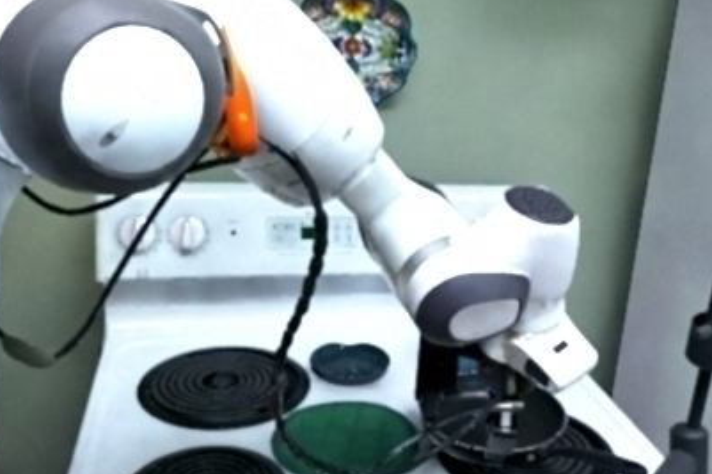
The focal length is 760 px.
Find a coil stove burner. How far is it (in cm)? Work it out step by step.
Position in the image: (535, 471)
Edges: (472, 473), (589, 473)
Apparent size = 589 - 472 = 117 px
Real size ≈ 15.1 cm
Depth = focal length · real size / apparent size = 760 · 15.1 / 117 = 98.1 cm
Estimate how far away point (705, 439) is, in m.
0.436
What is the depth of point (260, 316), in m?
1.312
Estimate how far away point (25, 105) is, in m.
0.337
